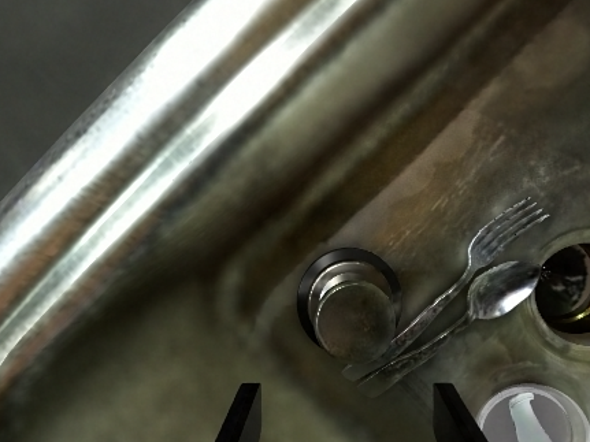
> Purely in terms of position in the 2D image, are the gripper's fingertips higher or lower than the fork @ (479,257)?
lower
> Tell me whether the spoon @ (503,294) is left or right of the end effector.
right
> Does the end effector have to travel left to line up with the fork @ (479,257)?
no
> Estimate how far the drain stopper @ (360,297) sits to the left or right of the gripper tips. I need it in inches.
0.5 in to the right
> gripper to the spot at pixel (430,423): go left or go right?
right
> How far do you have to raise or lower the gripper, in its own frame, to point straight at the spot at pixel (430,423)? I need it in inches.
4.0 in down
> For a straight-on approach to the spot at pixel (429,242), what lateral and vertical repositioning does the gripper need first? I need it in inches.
2.8 in to the right; 1.7 in up
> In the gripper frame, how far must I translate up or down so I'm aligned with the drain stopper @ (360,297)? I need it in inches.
0.7 in up
